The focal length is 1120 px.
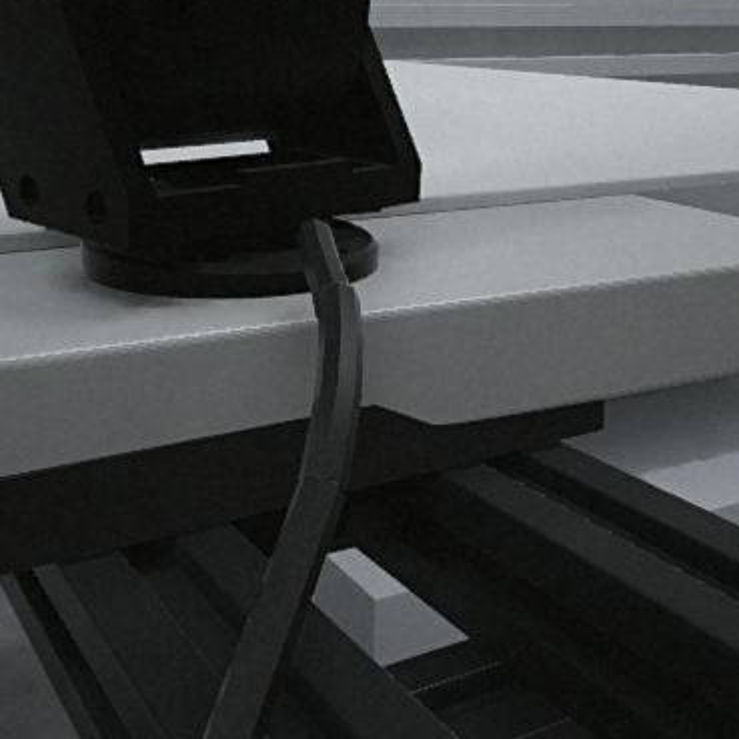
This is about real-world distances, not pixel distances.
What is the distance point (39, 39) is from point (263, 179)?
0.046 meters

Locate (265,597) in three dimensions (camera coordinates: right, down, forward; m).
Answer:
(-0.012, 0.026, 0.132)

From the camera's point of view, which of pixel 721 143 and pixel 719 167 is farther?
pixel 721 143

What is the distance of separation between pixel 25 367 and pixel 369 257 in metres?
0.076

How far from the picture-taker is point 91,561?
18.0 cm

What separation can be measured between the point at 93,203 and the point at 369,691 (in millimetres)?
96

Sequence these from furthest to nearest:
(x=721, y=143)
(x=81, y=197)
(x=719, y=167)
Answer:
(x=721, y=143)
(x=719, y=167)
(x=81, y=197)

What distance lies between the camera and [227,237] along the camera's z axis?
21.1 cm

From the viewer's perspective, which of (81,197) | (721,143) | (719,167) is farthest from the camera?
(721,143)

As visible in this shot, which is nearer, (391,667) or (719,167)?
(391,667)

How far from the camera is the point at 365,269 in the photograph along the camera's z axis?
0.715 ft

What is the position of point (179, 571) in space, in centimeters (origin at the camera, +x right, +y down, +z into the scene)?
(-3.2, 3.3, 18.8)

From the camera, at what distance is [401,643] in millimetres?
1388

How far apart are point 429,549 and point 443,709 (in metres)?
0.034

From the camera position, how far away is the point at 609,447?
181.3cm

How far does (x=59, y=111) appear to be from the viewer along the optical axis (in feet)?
0.620

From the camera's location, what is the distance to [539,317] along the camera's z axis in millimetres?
214

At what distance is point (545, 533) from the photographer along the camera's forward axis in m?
0.188

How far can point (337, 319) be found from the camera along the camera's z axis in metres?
0.159

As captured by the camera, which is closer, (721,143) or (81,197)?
(81,197)

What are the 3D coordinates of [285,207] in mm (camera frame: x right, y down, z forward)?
(-16, -31, 211)

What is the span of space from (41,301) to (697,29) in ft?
6.196

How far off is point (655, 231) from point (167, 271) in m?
0.125
